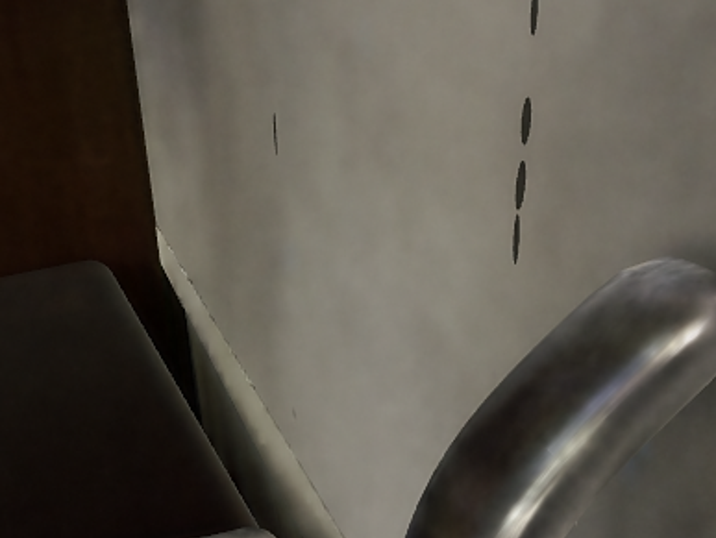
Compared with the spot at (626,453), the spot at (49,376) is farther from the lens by 21.1 in.
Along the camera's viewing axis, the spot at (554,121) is 6.5 in out.
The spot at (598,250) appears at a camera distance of 6.1 in.
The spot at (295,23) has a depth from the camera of 12.7 in.
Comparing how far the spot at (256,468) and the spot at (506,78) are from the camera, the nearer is the spot at (506,78).
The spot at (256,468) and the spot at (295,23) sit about 15.9 in from each other.
